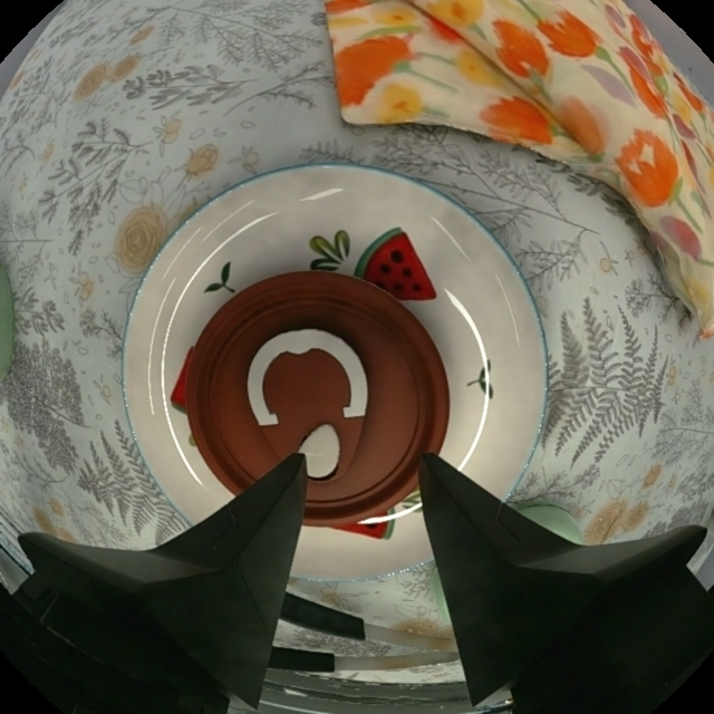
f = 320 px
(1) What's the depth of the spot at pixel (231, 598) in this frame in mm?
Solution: 40 millimetres
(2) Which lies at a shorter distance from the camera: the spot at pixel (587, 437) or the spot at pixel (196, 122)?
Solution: the spot at pixel (196, 122)
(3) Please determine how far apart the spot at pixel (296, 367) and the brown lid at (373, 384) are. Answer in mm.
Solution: 32 millimetres
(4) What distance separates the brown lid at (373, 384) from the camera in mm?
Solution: 129 millimetres
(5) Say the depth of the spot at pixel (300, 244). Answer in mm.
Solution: 134 millimetres
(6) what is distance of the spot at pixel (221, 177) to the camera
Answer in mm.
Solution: 137 millimetres
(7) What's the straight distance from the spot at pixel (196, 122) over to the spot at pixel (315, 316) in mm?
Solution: 140 millimetres
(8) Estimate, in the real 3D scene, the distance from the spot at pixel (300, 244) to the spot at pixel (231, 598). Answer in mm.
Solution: 130 millimetres
